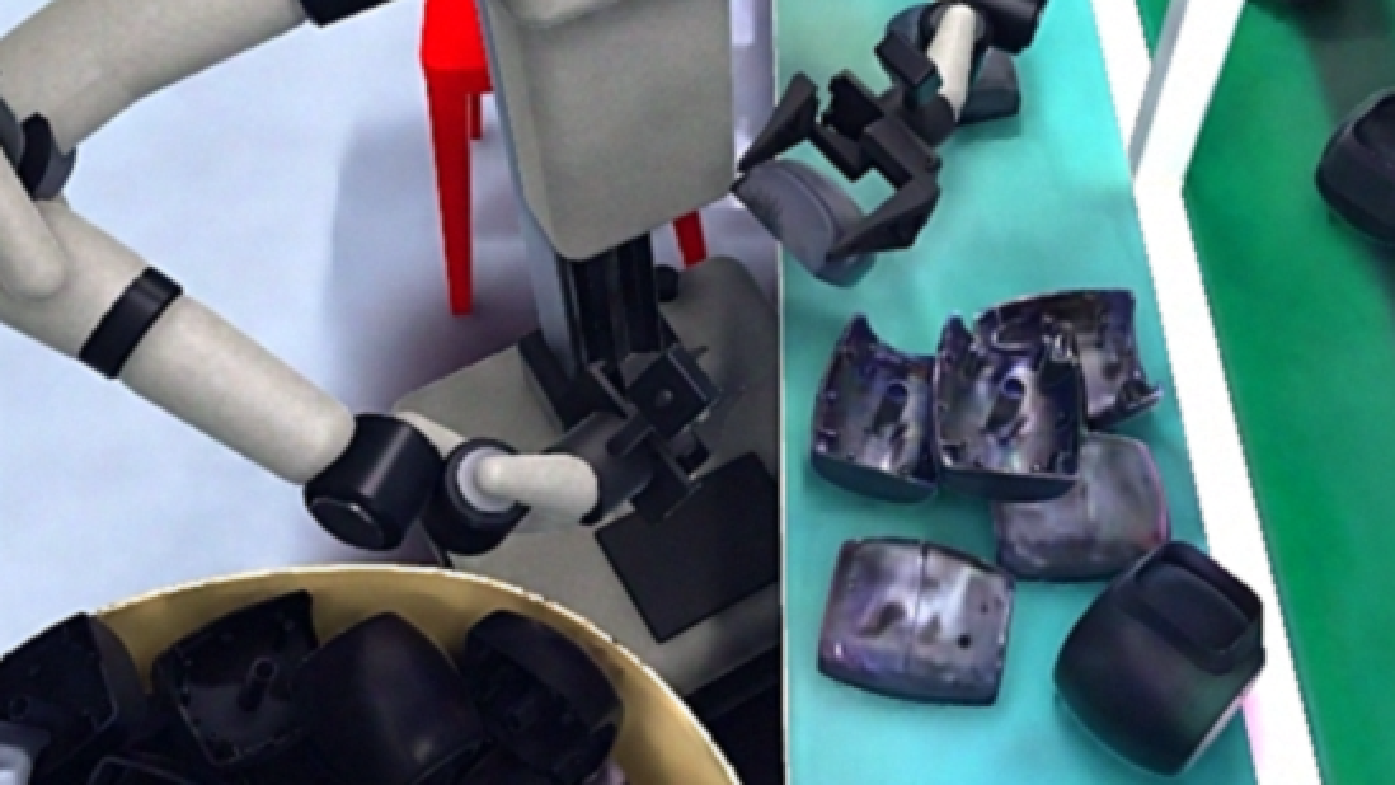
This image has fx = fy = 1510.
the dark housing at column 905, row 641, width
Answer in centimetres.
around 12.0 centimeters
Depth of the housing at column 423, row 712 from the viewer? Answer in centimetres.
around 107.8 centimeters
Could you tell me how far apart the dark housing at column 905, row 641 and the housing at column 423, row 712 really are? Answer in centimetres.
around 36.3 centimeters
Please tell me the depth of the dark grey housing at column 804, row 224 as seen from the camera. Answer in centimetres.
around 105.8 centimeters
